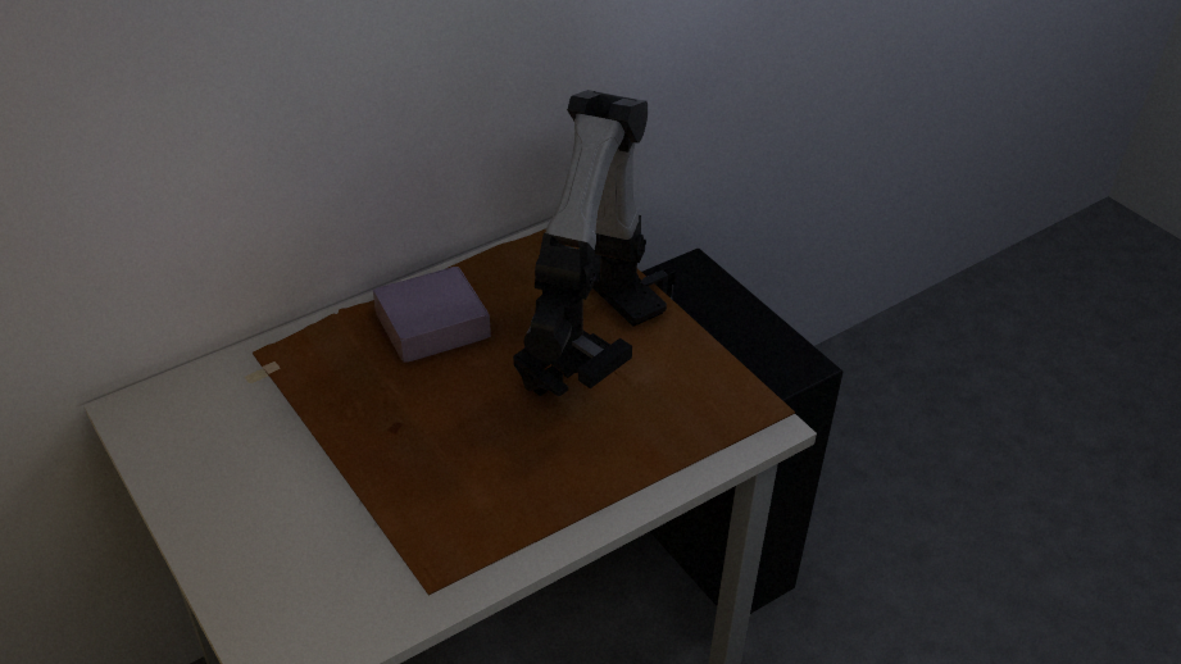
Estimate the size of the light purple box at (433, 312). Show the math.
Actual size ≈ 16.5 cm
Opposite edges: (383, 327), (479, 299)
Size in the image = √((479 − 383)² + (327 − 299)²) = 100 px
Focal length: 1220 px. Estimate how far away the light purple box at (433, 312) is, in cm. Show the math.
Depth = focal length × actual size / size in the image = 1220 × 16.5 / 100 = 201.3 cm
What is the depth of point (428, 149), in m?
2.016
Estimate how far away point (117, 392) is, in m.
1.934
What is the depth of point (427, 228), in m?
2.119
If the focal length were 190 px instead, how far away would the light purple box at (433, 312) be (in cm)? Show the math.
Depth = focal length × actual size / size in the image = 190 × 16.5 / 100 = 31.4 cm
